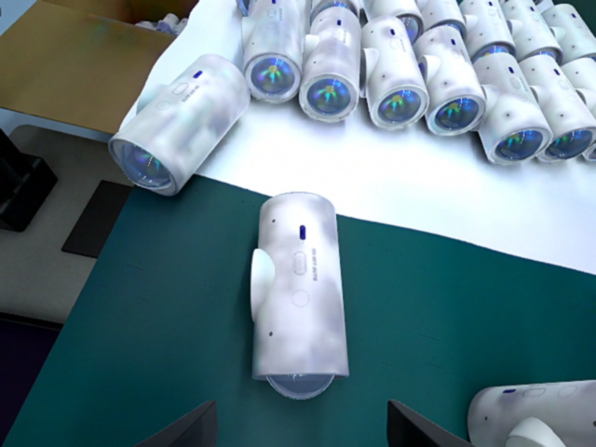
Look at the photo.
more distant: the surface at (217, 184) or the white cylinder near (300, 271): surface at (217, 184)
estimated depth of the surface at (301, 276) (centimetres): 16.2
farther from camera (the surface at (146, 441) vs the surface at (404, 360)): surface at (404, 360)
